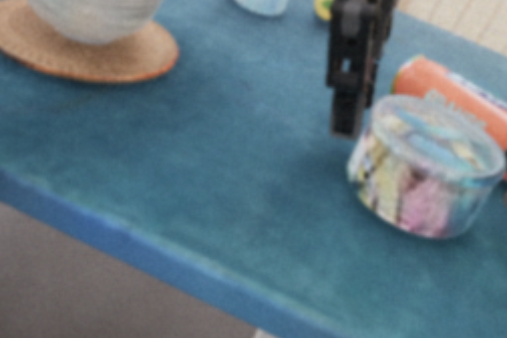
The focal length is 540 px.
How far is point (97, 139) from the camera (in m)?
0.358
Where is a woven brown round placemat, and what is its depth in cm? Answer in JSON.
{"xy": [9, 25], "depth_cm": 43.0}
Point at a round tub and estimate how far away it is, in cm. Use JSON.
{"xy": [391, 182], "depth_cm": 37.3}
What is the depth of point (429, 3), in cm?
130.2
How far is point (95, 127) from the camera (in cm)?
36.8
